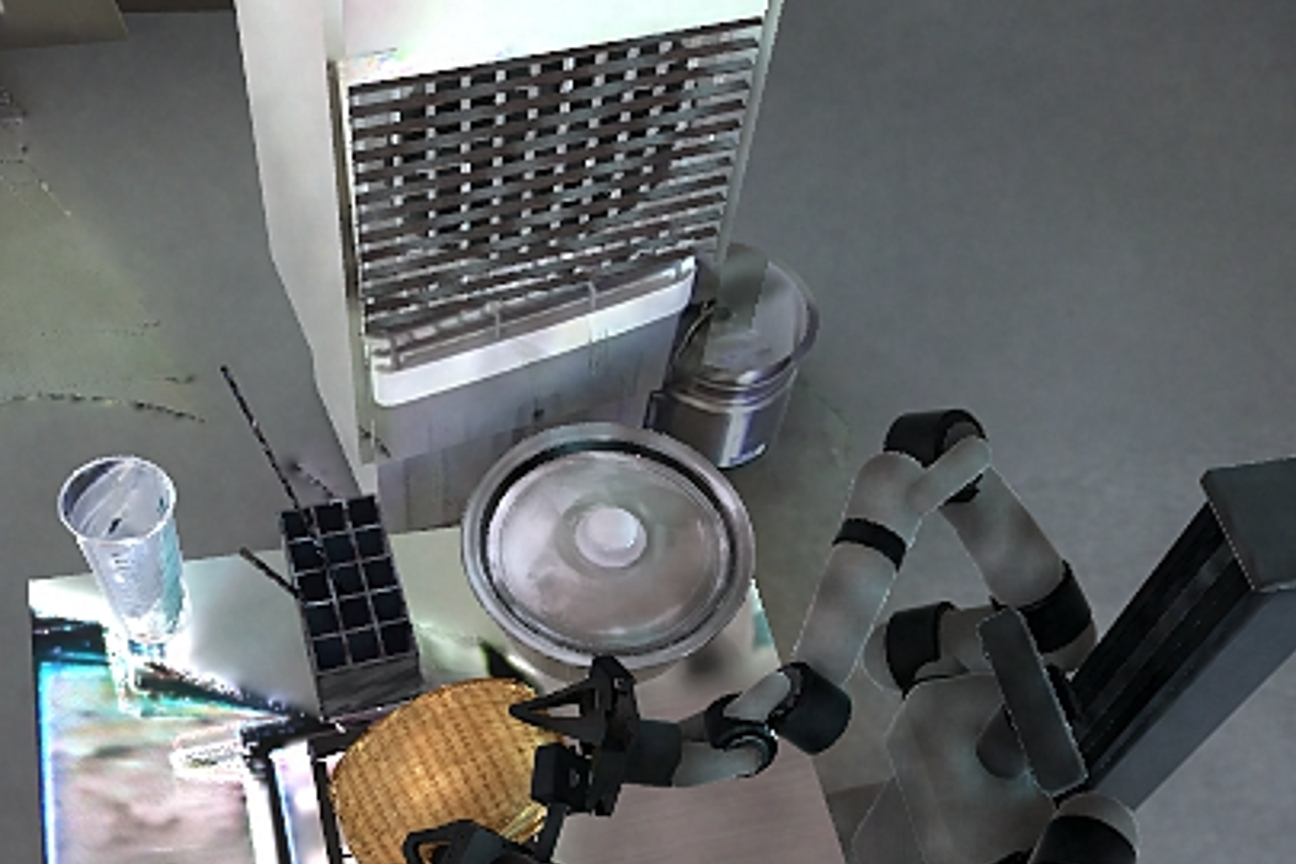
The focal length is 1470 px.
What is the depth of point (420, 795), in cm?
113.7
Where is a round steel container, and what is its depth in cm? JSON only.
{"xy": [654, 449], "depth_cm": 149.6}
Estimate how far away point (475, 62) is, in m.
1.605
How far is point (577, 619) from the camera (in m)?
1.370
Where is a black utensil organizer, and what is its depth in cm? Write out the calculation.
Position in the image: (356, 542)
Edges: (328, 502), (375, 706)
Apparent size = sqrt((375 - 328)**2 + (706 - 502)**2) = 209 px
Actual size ~ 20.1 cm
Depth = focal length * actual size / apparent size = 1470 * 20.1 / 209 = 141.4 cm
